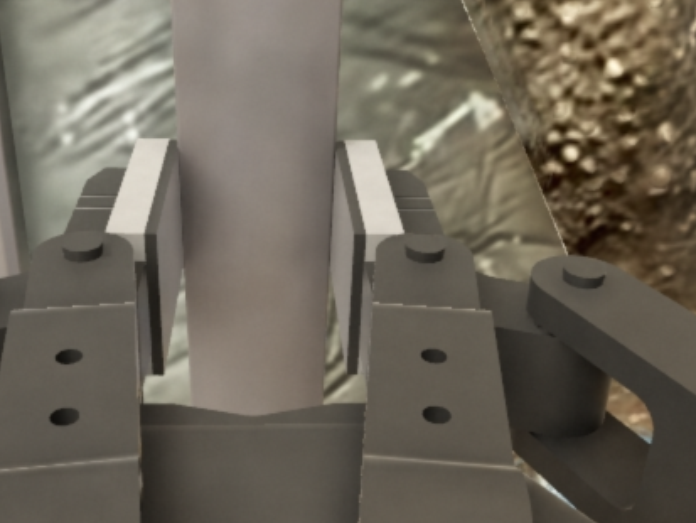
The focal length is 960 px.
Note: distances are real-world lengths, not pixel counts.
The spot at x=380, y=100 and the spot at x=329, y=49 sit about 44 millimeters from each other.
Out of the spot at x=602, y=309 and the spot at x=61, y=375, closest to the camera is the spot at x=61, y=375.
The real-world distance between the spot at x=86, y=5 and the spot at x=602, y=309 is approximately 109 millimeters.
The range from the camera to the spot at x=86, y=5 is 169 millimeters.
